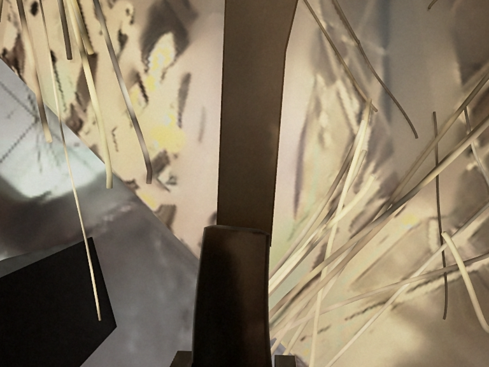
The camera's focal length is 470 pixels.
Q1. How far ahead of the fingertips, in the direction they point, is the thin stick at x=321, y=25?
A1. 0.068 m

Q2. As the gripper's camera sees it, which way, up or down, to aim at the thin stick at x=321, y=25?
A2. up

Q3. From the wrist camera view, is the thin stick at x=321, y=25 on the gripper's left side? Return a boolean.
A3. false

